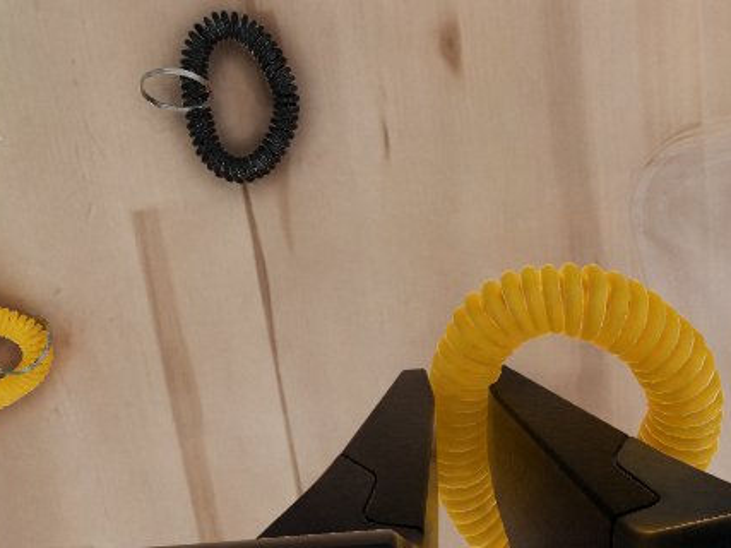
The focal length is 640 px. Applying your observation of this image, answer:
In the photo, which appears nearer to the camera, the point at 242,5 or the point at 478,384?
the point at 478,384

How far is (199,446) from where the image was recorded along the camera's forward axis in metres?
0.268

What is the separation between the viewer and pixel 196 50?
0.757 feet

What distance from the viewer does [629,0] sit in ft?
0.765

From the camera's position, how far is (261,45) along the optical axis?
230 mm

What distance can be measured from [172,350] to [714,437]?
21.4 centimetres

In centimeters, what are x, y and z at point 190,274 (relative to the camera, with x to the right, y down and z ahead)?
(-6.8, 0.0, 25.6)

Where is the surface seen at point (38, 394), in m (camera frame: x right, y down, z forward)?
(-0.132, 0.049, 0.266)

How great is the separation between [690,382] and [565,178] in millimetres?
172

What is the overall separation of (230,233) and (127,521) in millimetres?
131

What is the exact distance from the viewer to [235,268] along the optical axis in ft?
0.835

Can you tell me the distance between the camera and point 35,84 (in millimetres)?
245

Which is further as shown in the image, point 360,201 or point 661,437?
point 360,201

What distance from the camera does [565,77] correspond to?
0.238 meters

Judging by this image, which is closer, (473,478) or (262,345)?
(473,478)

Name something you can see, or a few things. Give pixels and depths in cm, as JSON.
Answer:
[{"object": "yellow spring keychain", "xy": [29, 367], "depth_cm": 24.3}, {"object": "black spring keychain", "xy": [271, 64], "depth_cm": 23.0}]

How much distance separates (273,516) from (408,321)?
102 millimetres

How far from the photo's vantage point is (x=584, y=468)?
65 millimetres
